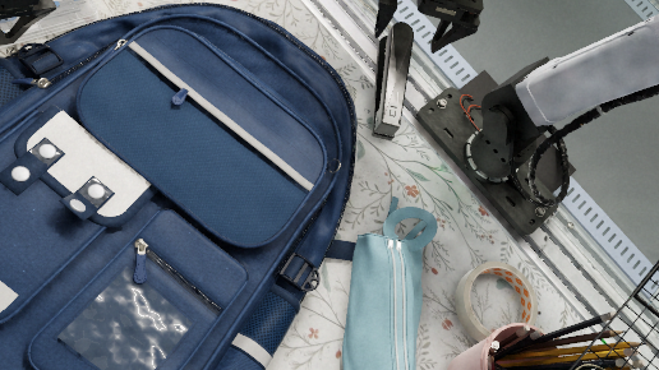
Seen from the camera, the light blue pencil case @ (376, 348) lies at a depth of 71.5 centimetres.
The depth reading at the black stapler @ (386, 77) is 84.6 centimetres.
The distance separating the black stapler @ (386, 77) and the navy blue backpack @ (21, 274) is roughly 44.0 centimetres.
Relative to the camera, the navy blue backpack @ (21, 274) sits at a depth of 63.7 centimetres.
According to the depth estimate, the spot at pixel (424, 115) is 87.0 centimetres from the camera.
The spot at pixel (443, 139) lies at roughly 86.4 centimetres from the camera.
